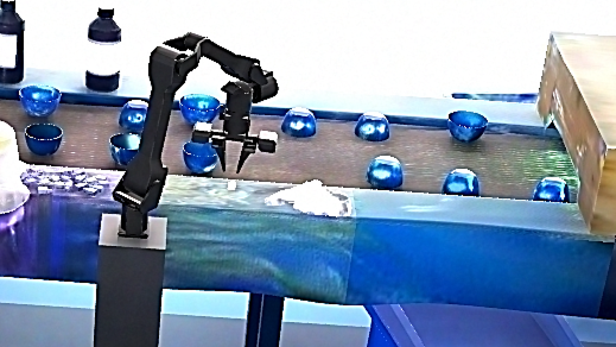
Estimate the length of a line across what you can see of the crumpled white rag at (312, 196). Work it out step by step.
Real size: about 16.0 cm
Opposite edges: (282, 190), (351, 204)
Size in pixels = sqrt((351 - 282)^2 + (204 - 190)^2) = 70 px
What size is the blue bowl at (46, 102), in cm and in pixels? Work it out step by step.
Real size: about 9.0 cm
Opposite edges: (21, 101), (59, 101)
Size in pixels = 59 - 21 = 38 px
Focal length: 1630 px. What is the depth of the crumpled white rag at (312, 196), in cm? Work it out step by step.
Distance from the camera = focal length * real size / size in pixels = 1630 * 16.0 / 70 = 372.6 cm
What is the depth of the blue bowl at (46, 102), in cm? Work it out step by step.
Distance from the camera = focal length * real size / size in pixels = 1630 * 9.0 / 38 = 386.1 cm
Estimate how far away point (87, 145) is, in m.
3.872
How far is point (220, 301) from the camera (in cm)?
480.6
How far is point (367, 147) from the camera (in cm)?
398.6
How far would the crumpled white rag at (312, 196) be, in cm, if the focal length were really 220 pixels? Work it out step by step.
Distance from the camera = focal length * real size / size in pixels = 220 * 16.0 / 70 = 50.3 cm
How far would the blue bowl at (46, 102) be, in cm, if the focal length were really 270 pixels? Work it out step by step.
Distance from the camera = focal length * real size / size in pixels = 270 * 9.0 / 38 = 63.9 cm
